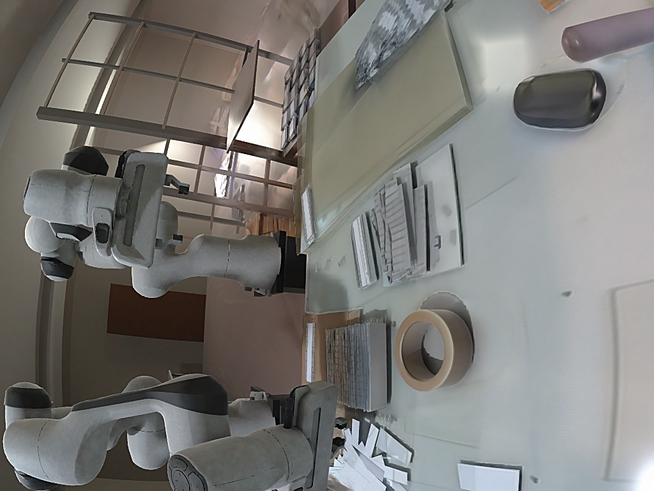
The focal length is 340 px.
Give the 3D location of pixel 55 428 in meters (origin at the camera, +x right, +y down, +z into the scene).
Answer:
(-0.403, 0.272, 0.332)

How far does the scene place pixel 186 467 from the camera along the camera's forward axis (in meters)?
0.291

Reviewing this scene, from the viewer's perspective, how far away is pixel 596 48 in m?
0.085

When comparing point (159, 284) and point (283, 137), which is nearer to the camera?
point (159, 284)

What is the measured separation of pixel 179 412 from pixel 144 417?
1.292 ft

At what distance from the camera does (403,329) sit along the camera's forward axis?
414 mm

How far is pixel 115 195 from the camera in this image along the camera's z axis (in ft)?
1.469

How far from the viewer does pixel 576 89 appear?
249 millimetres

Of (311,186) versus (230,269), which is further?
(230,269)

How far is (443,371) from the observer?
34.4 centimetres

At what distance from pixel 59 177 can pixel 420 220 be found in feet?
1.822

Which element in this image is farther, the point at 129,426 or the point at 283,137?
the point at 283,137

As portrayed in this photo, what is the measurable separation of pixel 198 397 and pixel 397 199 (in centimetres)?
39.3

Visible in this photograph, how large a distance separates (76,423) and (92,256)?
1.857 ft

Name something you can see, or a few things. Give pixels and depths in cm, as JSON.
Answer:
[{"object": "brown tape roll", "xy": [454, 341], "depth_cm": 34.3}, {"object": "black rounded block", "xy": [551, 106], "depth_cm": 27.7}]

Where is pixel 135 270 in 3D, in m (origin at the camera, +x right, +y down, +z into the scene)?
(-0.470, 0.060, 0.731)

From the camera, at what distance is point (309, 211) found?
0.757 m

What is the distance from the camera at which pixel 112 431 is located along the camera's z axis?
563 mm
